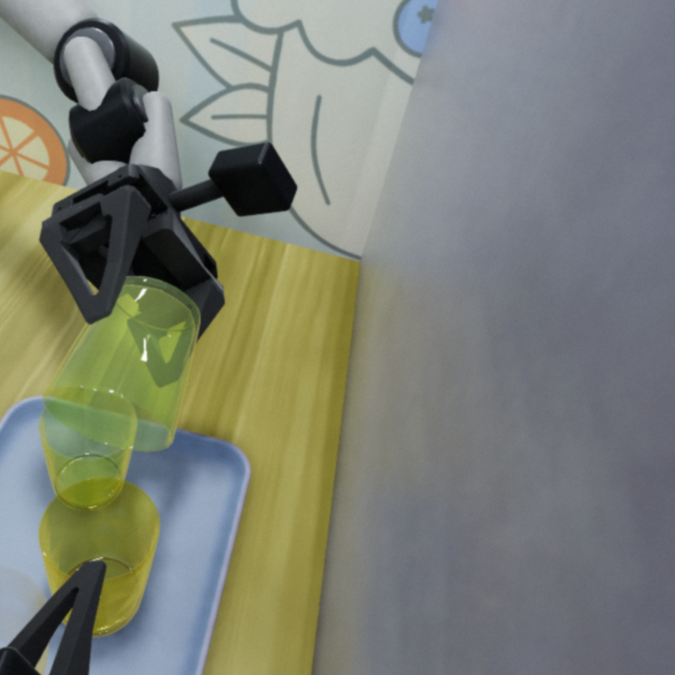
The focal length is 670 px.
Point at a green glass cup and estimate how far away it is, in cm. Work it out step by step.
Location: (125, 408)
Edge pixels: (101, 442), (143, 276)
Apparent size = sqrt((143 - 101)^2 + (442 - 276)^2) = 171 px
Physical size: about 9.9 cm
Depth = focal length * physical size / apparent size = 670 * 9.9 / 171 = 38.8 cm
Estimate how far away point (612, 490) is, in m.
0.138
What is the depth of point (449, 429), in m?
0.270
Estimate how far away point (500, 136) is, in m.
0.298
